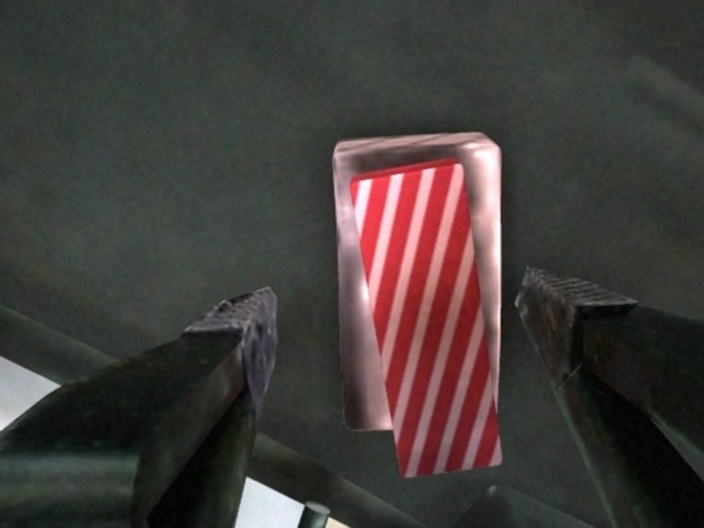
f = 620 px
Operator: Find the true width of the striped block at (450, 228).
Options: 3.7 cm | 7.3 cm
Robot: 3.7 cm
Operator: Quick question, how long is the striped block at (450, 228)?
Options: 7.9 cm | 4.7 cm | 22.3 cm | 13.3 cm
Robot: 7.9 cm
